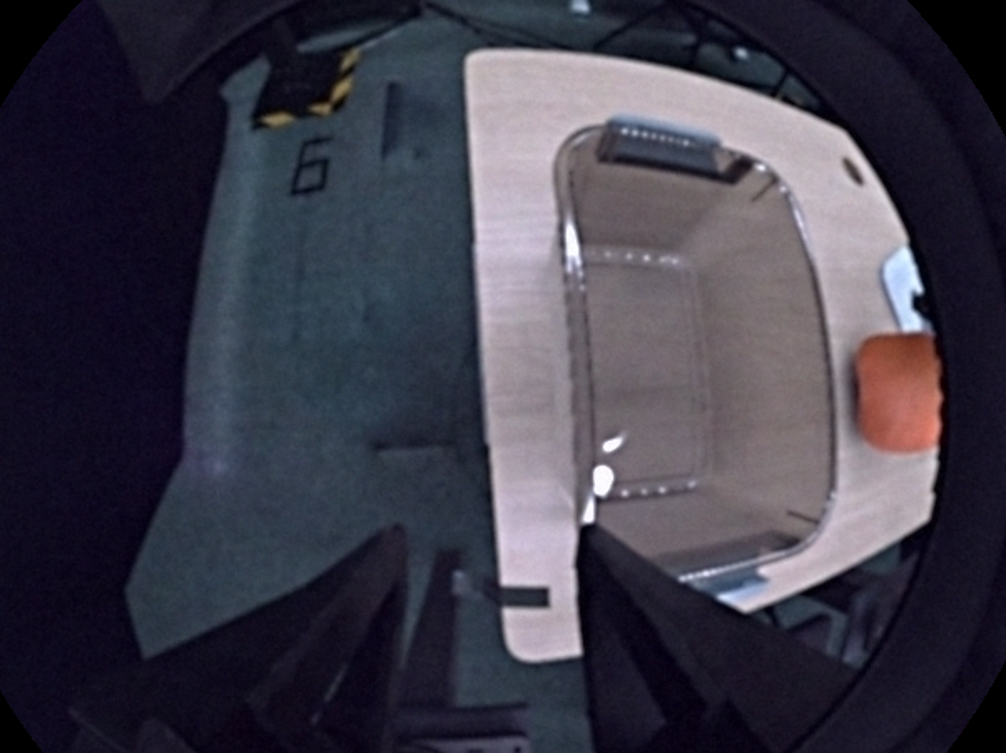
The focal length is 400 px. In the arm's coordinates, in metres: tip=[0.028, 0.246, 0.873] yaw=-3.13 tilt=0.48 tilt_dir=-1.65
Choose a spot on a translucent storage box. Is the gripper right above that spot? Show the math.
Translucent storage box: at (726, 288)
Spot straight below the gripper: (477, 440)
Gap right in the image ≈ 0.185 m
Gap up in the image ≈ 0.130 m
Image right, in the arm's axes = (cos(yaw), sin(yaw)) = (cos(-3.13), sin(-3.13)) = (-1.000, -0.012)
Image up, in the arm's axes = (-sin(yaw), cos(yaw)) = (0.012, -1.000)
Move = gap right · image right + gap up · image up = 0.185 · (-1.000, -0.012) + 0.130 · (0.012, -1.000) = (-0.183, -0.132) m
New position = tip + move = (0.028, 0.246) + (-0.183, -0.132) = (-0.155, 0.114) m
Distance to move = √((-0.183)² + (-0.132)²) = 0.226 m
Lined up (within 0.02 m)? 0.226 ≥ 0.02, so no
